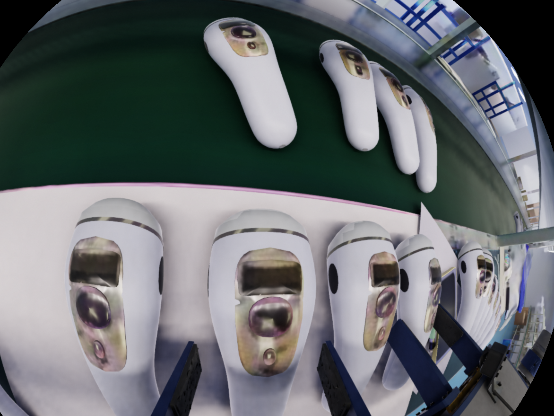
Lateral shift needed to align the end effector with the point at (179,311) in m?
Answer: Left: 0.062 m.
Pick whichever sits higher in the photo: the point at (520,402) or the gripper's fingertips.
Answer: The gripper's fingertips.
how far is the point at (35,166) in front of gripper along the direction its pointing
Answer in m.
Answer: About 0.031 m.
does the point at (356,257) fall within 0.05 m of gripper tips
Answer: Nope.
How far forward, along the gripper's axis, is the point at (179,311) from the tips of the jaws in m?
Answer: About 0.030 m.
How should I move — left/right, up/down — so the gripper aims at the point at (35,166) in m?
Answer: Left: 0.230 m, then up: 0.151 m.
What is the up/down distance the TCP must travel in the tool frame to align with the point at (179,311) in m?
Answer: Up: 0.018 m.
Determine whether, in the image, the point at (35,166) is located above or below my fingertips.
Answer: Above.
